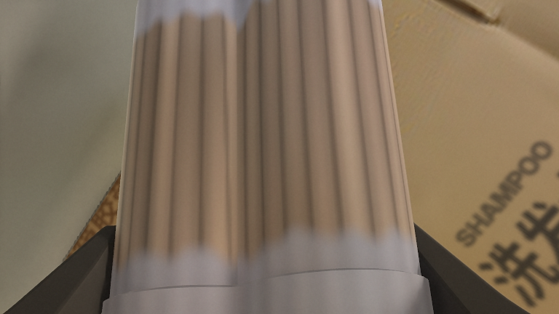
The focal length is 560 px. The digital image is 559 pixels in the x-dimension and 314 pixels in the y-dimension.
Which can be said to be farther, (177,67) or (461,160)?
(461,160)

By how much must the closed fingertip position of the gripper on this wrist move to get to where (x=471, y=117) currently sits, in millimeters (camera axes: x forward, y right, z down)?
(66, 64, -30)

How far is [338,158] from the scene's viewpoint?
87 millimetres

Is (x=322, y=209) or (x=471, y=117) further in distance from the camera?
(x=471, y=117)

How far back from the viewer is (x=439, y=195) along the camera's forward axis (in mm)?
179

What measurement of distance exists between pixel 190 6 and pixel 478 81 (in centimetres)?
10.5

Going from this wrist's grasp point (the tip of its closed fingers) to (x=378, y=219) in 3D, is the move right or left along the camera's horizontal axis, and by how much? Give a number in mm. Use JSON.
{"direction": "right", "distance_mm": 19}

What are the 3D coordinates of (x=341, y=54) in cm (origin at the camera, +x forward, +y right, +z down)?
(9.5, 1.0, -1.7)

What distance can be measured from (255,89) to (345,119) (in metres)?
0.017

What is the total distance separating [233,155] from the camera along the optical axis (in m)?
0.096

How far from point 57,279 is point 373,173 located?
0.164 feet

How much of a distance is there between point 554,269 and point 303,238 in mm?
116

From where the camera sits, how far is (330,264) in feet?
0.262

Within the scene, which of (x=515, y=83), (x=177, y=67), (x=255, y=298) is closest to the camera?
(x=255, y=298)

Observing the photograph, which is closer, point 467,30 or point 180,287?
point 180,287

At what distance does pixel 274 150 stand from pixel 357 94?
17mm

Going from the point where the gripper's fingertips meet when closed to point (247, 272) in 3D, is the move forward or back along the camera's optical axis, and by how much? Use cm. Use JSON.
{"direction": "back", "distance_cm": 2.4}

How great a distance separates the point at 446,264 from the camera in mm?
87

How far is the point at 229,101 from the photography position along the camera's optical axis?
3.95 inches

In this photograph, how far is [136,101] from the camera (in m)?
0.105

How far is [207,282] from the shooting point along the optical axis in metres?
0.086

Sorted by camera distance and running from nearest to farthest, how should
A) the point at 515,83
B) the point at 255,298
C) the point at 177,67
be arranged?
the point at 255,298
the point at 177,67
the point at 515,83

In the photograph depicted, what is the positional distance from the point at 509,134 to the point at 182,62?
0.112 meters

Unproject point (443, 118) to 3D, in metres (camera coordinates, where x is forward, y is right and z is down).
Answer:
(0.180, 0.052, -0.012)

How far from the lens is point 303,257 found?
0.081 meters

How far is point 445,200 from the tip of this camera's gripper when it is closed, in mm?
88

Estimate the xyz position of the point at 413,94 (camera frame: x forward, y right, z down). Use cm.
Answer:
(18.4, 4.4, -2.0)
